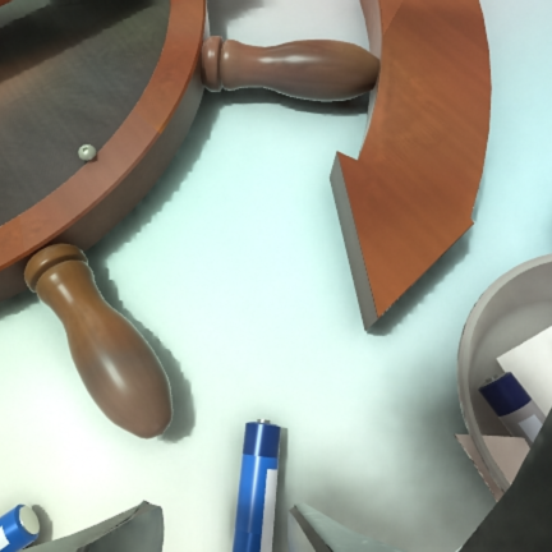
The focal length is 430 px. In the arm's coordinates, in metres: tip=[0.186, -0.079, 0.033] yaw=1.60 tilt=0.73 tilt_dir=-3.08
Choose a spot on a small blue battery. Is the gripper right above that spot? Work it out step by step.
Small blue battery: at (249, 532)
Spot straight below the gripper: (234, 478)
Error right in the picture ≈ 0.007 m
Error up in the picture ≈ -0.015 m
Picture right, in the arm's axes = (cos(yaw), sin(yaw)) = (cos(1.60), sin(1.60)) = (-0.029, 1.000)
Picture up, in the arm's axes = (-sin(yaw), cos(yaw)) = (-1.000, -0.029)
Move = error right × picture right + error up × picture up = 0.007 × (-0.029, 1.000) + (-0.015) × (-1.000, -0.029) = (0.015, 0.007) m
New position = tip + move = (0.186, -0.079) + (0.015, 0.007) = (0.201, -0.072) m
Length of the move = √(0.015² + 0.007²) = 0.017 m
Lined up (within 0.02 m)? 0.017 < 0.02, so yes
